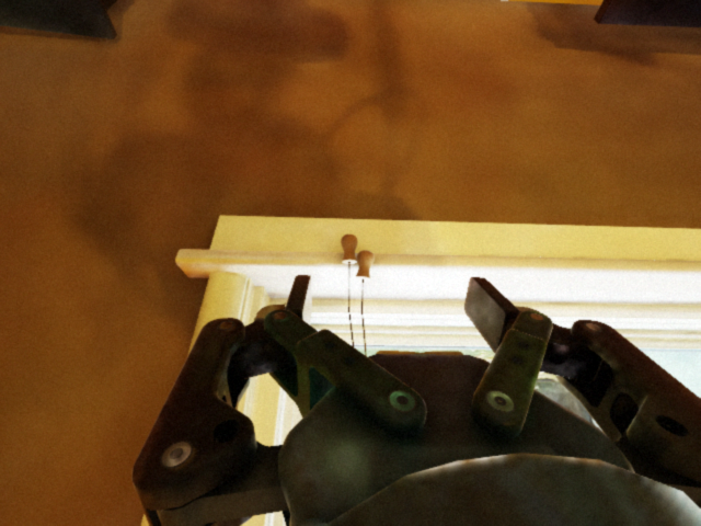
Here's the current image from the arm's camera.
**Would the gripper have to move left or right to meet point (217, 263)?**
left

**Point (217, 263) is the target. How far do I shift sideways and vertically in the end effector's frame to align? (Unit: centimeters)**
16.2 centimetres left; 5.0 centimetres down

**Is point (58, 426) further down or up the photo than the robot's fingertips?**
down

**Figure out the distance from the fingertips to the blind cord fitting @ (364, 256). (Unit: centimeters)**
~14.2 centimetres

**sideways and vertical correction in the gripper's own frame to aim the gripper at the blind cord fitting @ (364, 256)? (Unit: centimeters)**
0.1 centimetres left; 3.8 centimetres down

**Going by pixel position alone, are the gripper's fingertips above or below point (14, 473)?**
above

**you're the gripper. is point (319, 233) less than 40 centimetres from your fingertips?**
yes

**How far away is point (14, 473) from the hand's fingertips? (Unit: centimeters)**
~35.9 centimetres

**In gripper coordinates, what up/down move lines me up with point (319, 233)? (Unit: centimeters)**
3.2 centimetres down

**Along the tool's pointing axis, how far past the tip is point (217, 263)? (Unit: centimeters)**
~15.3 centimetres

